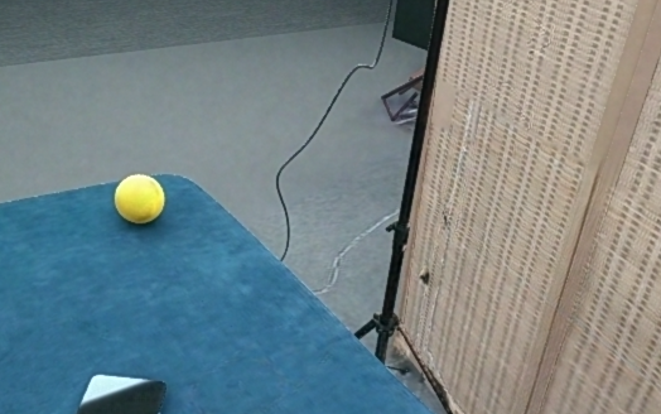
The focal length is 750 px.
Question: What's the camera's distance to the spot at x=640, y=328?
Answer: 1.19 meters.

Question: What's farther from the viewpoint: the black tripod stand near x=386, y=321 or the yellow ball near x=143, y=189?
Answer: The black tripod stand.

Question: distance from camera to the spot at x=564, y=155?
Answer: 1.30 meters.

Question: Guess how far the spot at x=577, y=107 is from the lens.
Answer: 1.26 meters.

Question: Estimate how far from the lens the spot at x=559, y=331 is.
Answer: 1.36 meters.

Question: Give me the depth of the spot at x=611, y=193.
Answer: 1.21 meters.

